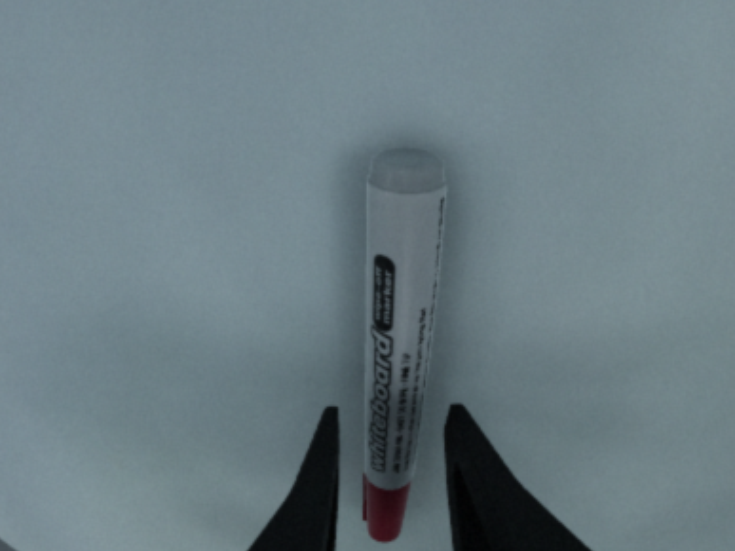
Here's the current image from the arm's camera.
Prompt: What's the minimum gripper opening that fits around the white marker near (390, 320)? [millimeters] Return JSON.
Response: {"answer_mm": 15}

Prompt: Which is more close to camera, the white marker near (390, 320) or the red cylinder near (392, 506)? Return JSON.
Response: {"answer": "white marker"}

